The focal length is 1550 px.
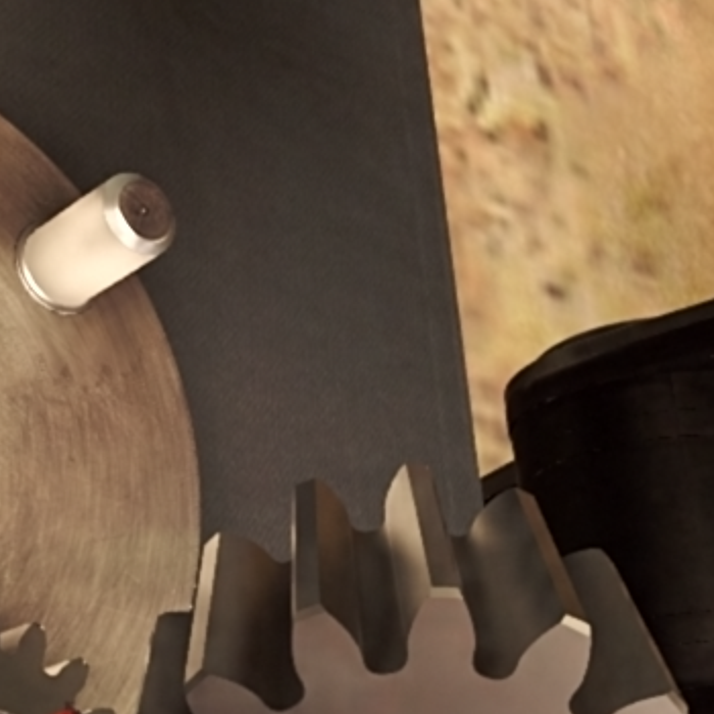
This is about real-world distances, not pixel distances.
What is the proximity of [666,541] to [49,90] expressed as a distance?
1.292ft

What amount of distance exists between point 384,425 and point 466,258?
5.086 ft

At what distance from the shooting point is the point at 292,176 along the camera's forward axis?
327mm

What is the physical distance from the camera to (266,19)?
1.108 feet

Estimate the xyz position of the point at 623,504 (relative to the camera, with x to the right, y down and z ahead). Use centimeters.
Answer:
(10.6, 5.9, 62.7)

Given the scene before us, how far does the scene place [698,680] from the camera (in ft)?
1.961

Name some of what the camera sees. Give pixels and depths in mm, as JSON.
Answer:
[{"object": "silver gear", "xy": [313, 664], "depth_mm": 99}]

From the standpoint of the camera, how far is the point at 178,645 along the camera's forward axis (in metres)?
0.119

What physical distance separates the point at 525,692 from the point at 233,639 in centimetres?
2.0

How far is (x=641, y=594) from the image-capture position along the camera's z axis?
0.614m

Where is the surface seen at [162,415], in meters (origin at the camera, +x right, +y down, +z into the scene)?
(-0.034, 0.010, 0.271)

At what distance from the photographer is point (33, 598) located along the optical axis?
0.790 feet

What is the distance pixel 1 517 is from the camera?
0.241 metres

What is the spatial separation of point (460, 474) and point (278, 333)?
54 mm

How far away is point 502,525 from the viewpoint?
11.8 cm

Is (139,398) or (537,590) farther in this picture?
(139,398)
